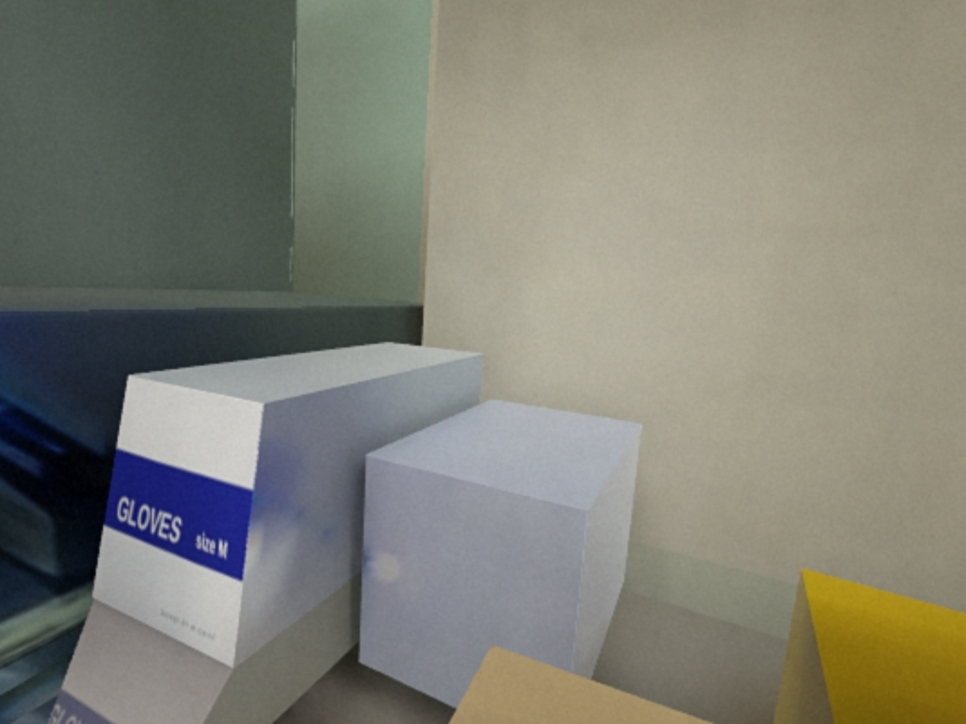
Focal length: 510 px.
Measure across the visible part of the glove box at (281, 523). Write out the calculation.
Physical size ~ 14.3 cm
Opposite edges: (261, 647), (309, 353)
Size in pixels = sqrt((309 - 261)**2 + (647 - 353)**2) = 298 px
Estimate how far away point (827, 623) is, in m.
0.151
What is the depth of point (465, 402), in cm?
34.3
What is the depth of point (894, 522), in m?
0.313
